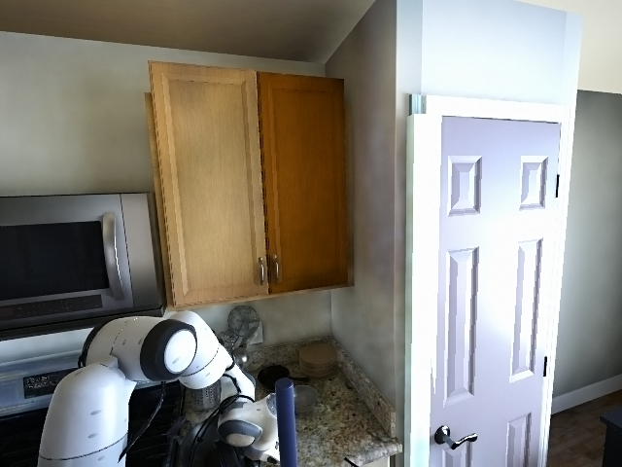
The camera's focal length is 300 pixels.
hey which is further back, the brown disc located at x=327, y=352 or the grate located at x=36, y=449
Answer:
brown disc
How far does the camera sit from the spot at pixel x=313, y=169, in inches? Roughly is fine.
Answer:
47
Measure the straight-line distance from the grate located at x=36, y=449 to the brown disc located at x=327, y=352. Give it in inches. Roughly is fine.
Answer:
46
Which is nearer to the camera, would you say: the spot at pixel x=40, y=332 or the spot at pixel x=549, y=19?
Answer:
spot at pixel x=40, y=332
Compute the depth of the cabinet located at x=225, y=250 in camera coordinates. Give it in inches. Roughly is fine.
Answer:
44
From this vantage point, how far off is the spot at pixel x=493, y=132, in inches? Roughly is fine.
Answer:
40
